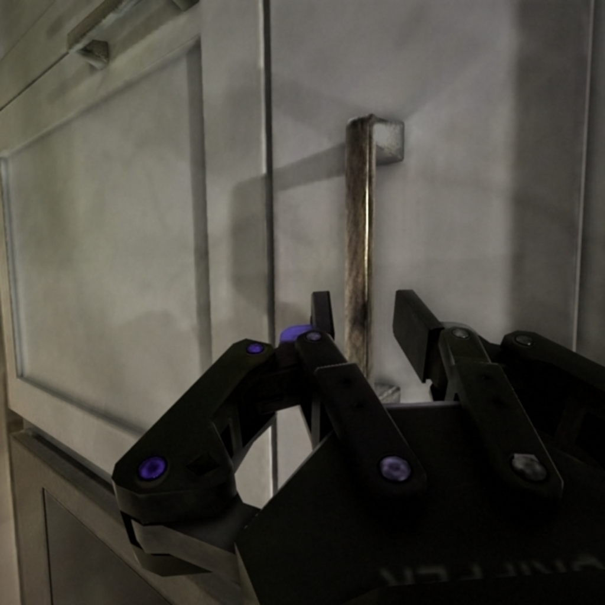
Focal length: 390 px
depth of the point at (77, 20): 38 centimeters
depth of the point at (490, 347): 13 centimeters
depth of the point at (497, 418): 9 centimeters
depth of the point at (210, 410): 9 centimeters
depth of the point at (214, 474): 8 centimeters
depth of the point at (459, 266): 18 centimeters
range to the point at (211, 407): 9 centimeters
